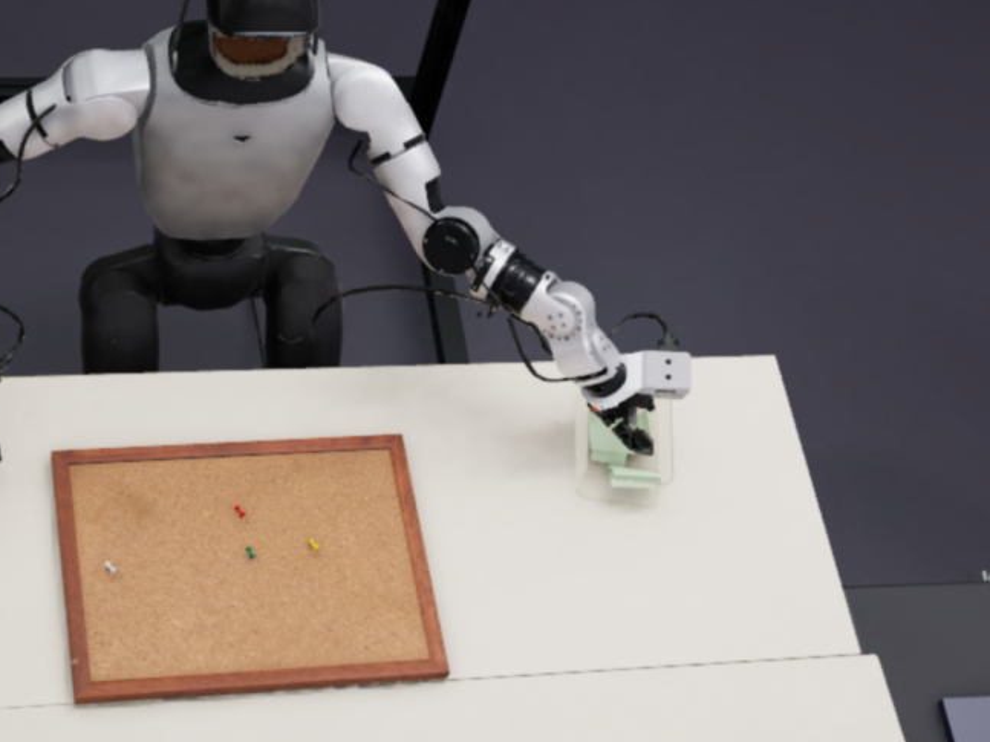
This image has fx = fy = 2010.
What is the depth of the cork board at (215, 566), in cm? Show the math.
Physical span ≈ 39.8 cm
Endpoints: (62, 577), (425, 552)
Span in the image = √((425 - 62)² + (577 - 552)²) = 364 px
Distance from the camera = focal length × physical span / span in the image = 2010 × 39.8 / 364 = 219.8 cm
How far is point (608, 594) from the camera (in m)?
2.24
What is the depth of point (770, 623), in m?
2.24
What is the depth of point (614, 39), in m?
3.75
